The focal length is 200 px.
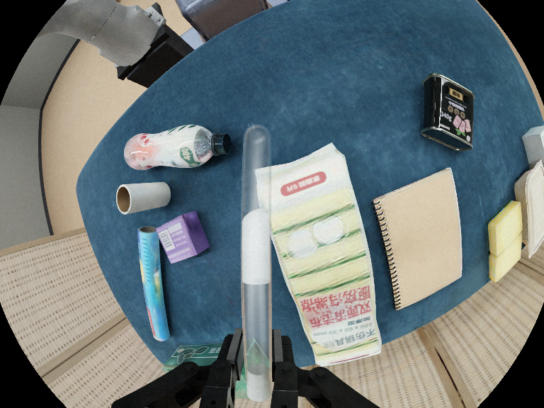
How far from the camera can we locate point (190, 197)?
0.331 meters

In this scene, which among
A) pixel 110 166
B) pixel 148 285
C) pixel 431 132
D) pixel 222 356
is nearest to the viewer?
pixel 222 356

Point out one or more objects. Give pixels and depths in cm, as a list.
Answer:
- blue cling film roll (151,248): 32.6 cm
- yellow sponges (496,223): 19.1 cm
- clear test tube (258,334): 11.0 cm
- black tin (450,125): 18.6 cm
- yellow package (343,308): 22.7 cm
- purple box (180,231): 29.3 cm

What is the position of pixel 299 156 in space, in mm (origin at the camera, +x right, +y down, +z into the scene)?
(41, -69, 285)

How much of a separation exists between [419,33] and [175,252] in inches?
24.00

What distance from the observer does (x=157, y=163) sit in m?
0.286

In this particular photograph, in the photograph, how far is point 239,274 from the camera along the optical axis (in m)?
0.329

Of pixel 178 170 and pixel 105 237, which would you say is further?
pixel 105 237

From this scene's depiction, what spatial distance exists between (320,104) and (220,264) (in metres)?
0.312

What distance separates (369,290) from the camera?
0.217m

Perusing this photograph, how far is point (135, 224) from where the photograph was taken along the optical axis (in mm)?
372

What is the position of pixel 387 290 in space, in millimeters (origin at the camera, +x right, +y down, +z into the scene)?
(198, 148, 279)

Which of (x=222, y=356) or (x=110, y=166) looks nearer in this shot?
(x=222, y=356)

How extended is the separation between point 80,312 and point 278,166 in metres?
0.965

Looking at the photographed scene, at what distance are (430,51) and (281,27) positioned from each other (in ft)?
0.928

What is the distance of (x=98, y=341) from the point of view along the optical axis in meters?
0.442

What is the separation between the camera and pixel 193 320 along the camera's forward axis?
37.2cm

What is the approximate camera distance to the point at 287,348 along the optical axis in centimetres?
10.8
